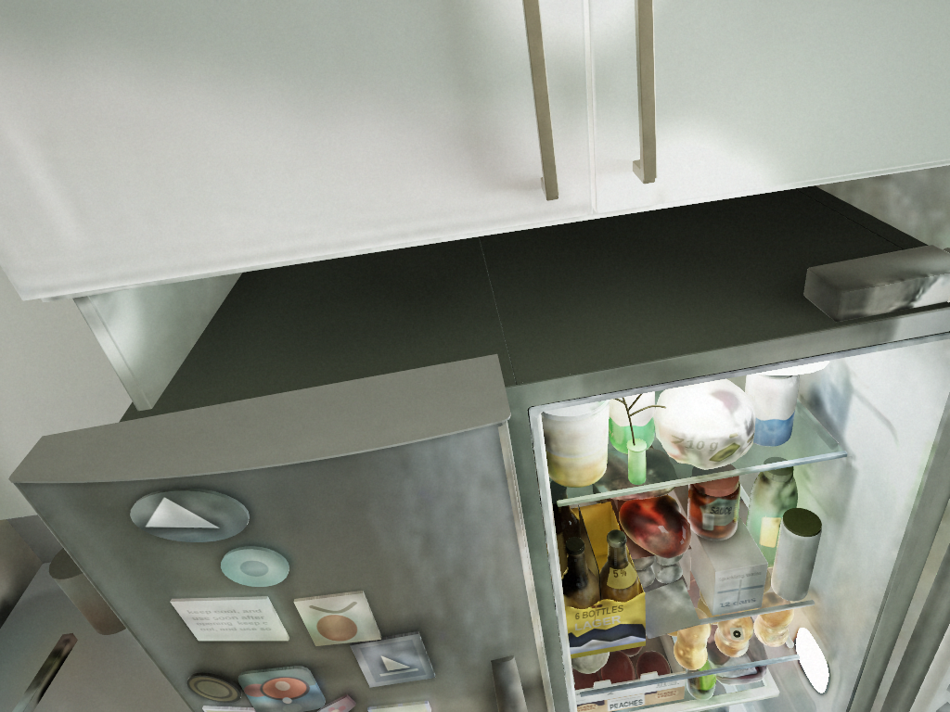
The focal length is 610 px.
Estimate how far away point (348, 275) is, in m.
0.87
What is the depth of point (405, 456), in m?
0.46
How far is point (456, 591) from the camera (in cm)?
55.4
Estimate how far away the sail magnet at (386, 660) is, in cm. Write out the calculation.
Real span: about 6.8 cm
Edges: (359, 665), (427, 654)
Span in the image = sqrt((427 - 359)^2 + (665 - 654)^2) = 69 px
Depth = focal length * real span / span in the image = 610 * 6.8 / 69 = 60.1 cm
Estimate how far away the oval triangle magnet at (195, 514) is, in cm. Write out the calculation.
Real span: about 9.9 cm
Edges: (129, 514), (249, 514)
Span in the image = 249 - 129 = 120 px
Depth = focal length * real span / span in the image = 610 * 9.9 / 120 = 50.3 cm
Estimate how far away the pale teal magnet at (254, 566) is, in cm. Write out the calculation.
Real span: about 5.9 cm
Edges: (220, 566), (289, 566)
Span in the image = 289 - 220 = 69 px
Depth = focal length * real span / span in the image = 610 * 5.9 / 69 = 52.2 cm
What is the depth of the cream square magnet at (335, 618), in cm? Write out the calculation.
Real span: about 6.5 cm
Edges: (304, 623), (372, 614)
Span in the image = sqrt((372 - 304)^2 + (623 - 614)^2) = 69 px
Depth = focal length * real span / span in the image = 610 * 6.5 / 69 = 57.5 cm
